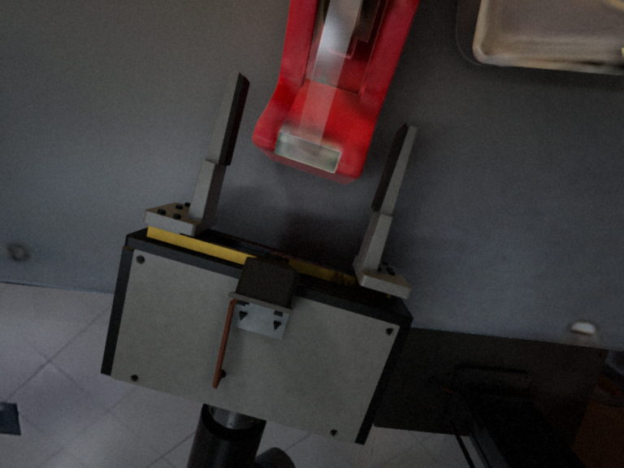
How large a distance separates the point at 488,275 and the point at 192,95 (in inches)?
9.65

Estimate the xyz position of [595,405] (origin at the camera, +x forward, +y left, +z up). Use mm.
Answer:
(989, -895, -542)

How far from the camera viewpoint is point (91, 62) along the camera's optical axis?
0.675 feet

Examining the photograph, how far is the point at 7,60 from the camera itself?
0.207m

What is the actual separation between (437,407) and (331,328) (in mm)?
774

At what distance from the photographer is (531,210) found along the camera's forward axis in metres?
0.220

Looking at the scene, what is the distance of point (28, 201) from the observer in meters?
0.231

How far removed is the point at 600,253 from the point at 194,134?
0.301 metres

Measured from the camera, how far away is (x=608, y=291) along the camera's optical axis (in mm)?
234

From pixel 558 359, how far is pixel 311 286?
0.843m

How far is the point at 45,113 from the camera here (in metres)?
0.215

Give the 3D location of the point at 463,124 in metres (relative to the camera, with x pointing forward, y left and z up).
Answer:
(0.208, -0.100, 0.072)

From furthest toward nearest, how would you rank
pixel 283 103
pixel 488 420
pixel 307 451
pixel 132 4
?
pixel 307 451 → pixel 488 420 → pixel 132 4 → pixel 283 103

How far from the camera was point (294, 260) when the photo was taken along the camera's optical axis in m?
0.175

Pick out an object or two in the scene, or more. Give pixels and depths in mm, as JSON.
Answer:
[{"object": "red tape dispenser", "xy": [333, 44], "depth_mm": 118}]

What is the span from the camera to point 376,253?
16.6 cm

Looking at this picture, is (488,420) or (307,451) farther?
(307,451)

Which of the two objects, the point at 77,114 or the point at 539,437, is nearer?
the point at 77,114
